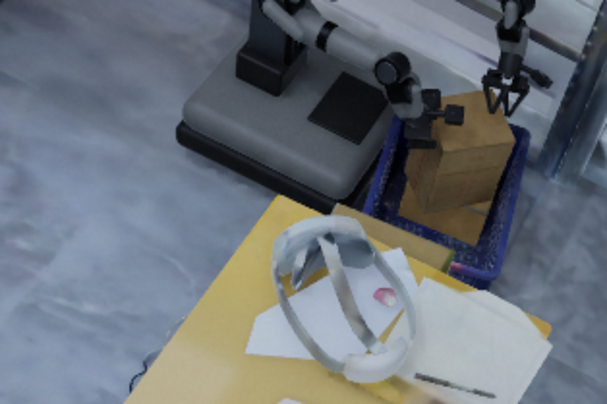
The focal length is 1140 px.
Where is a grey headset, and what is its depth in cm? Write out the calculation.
Pixel: (348, 240)
Edge pixels: (293, 224), (393, 374)
Apparent size = √((393 - 293)² + (374 - 224)²) = 180 px
Physical size ≈ 31.1 cm
Depth = focal length · physical size / apparent size = 1140 · 31.1 / 180 = 197.0 cm
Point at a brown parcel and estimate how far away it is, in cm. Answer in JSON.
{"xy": [468, 225], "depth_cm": 293.3}
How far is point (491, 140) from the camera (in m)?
2.682
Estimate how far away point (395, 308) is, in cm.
197.2
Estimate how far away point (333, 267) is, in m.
1.859
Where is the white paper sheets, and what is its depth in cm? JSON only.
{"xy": [468, 339], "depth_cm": 197.0}
